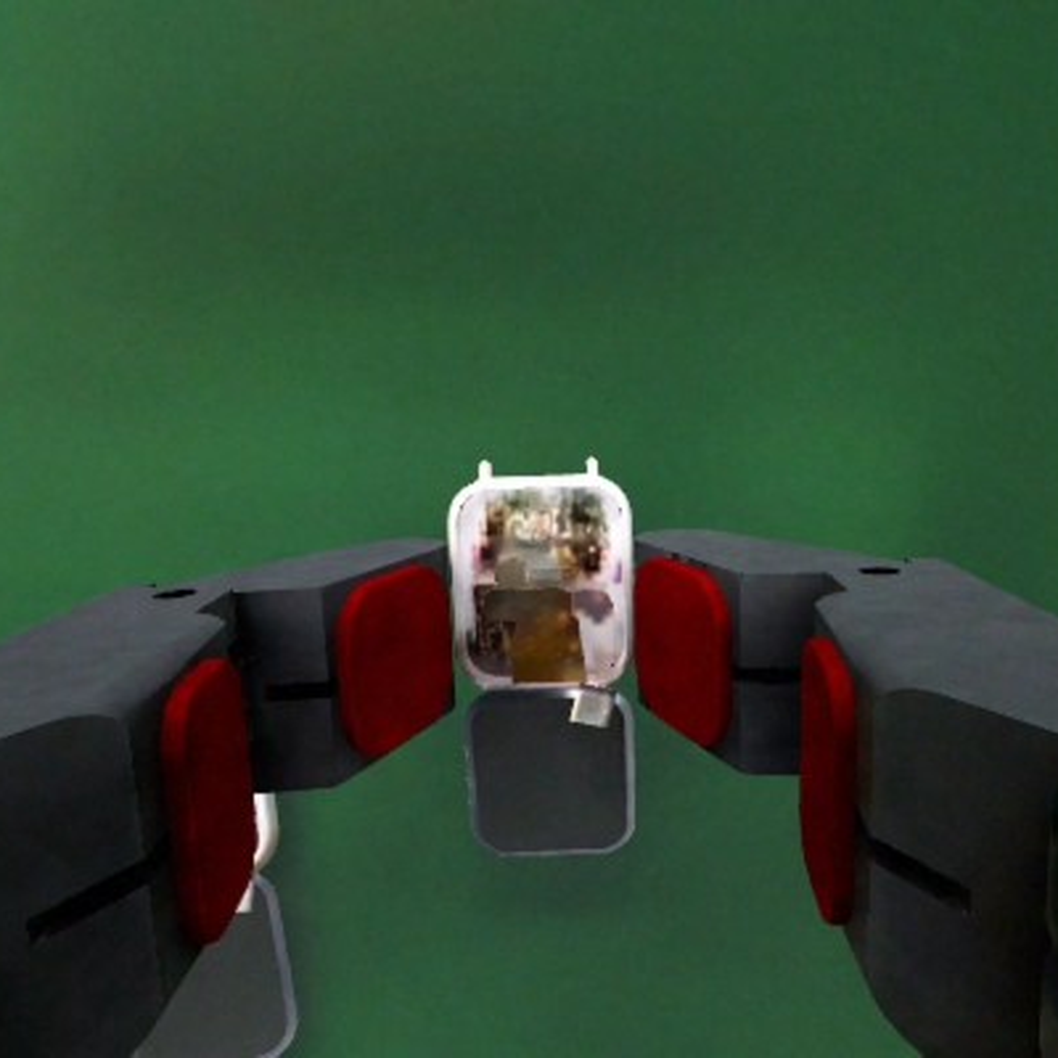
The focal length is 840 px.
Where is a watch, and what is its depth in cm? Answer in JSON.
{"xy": [530, 596], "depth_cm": 16.7}
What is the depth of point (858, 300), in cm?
26.9
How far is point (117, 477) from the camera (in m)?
0.246
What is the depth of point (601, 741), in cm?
17.5
